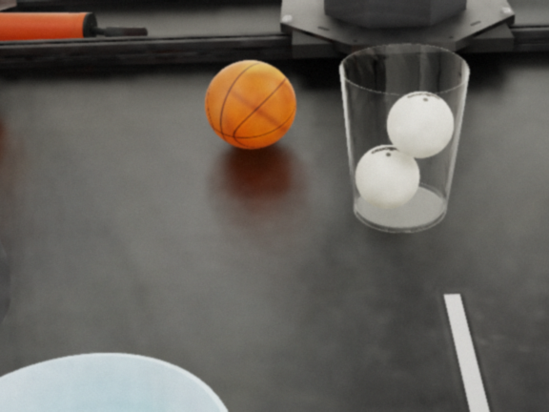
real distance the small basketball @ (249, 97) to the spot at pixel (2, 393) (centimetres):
35
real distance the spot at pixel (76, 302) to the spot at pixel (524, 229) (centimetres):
26
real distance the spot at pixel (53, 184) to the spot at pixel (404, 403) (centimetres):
30
